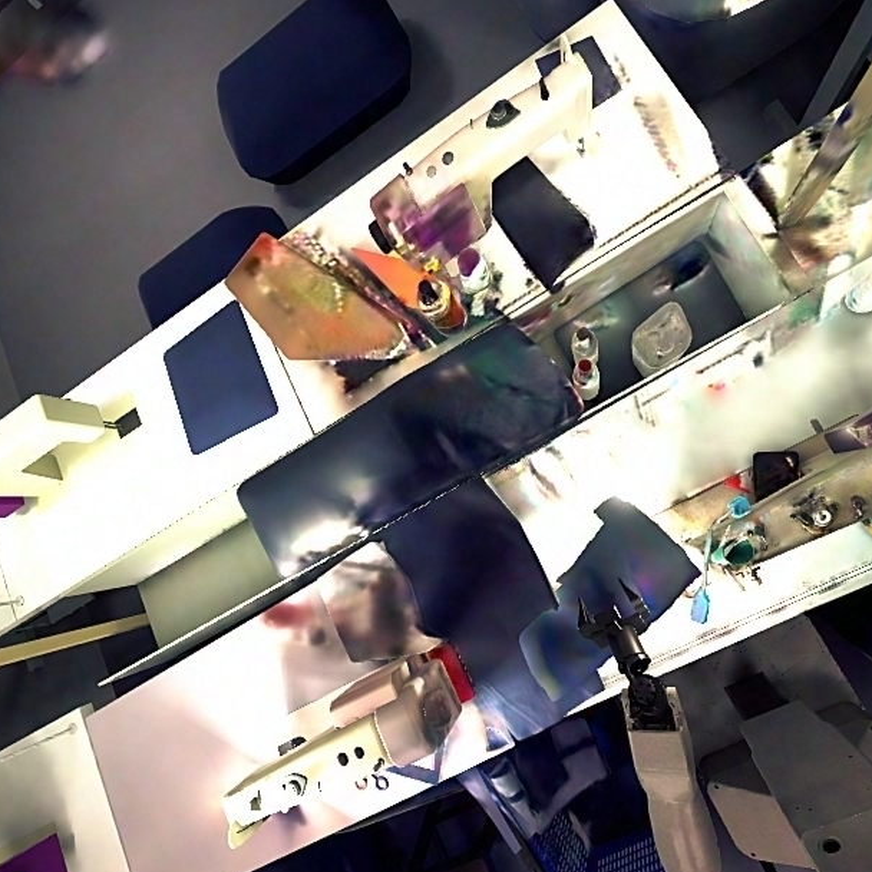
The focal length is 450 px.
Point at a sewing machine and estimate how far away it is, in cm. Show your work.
Position in the image: (327, 753)
Opposite edges: (235, 786), (451, 683)
Span in pixels = sqrt((451 - 235)^2 + (786 - 683)^2) = 239 px
True span ≈ 49.8 cm
Depth = focal length * true span / span in pixels = 450 * 49.8 / 239 = 93.8 cm
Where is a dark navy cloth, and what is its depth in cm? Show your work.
Position in the image: (452, 548)
Opposite edges: (434, 500), (553, 725)
Span in pixels = sqrt((553 - 434)^2 + (725 - 500)^2) = 255 px
True span ≈ 58.1 cm
Depth = focal length * true span / span in pixels = 450 * 58.1 / 255 = 102.5 cm
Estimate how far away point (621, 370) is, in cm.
120.2
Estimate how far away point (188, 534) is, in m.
1.391
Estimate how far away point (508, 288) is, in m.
1.112
